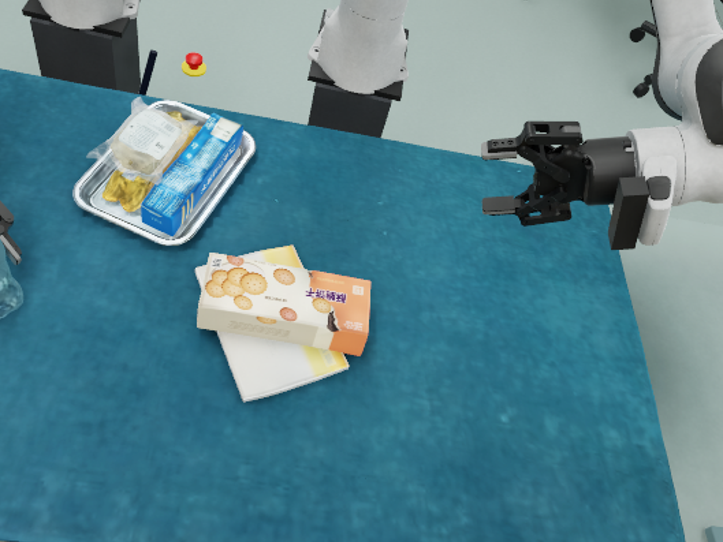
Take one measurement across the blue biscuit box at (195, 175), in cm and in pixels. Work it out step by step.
True size ≈ 6.4 cm
Edges: (174, 161), (210, 186)
Size in the image = √((210 - 174)² + (186 - 161)²) = 44 px
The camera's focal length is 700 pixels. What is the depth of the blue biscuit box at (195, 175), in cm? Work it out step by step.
Depth = focal length × true size / size in the image = 700 × 6.4 / 44 = 101.8 cm
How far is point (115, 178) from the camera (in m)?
1.02
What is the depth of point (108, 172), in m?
1.05
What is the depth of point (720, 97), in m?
0.70
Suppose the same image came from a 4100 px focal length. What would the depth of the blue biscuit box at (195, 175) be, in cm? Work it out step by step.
Depth = focal length × true size / size in the image = 4100 × 6.4 / 44 = 596.4 cm
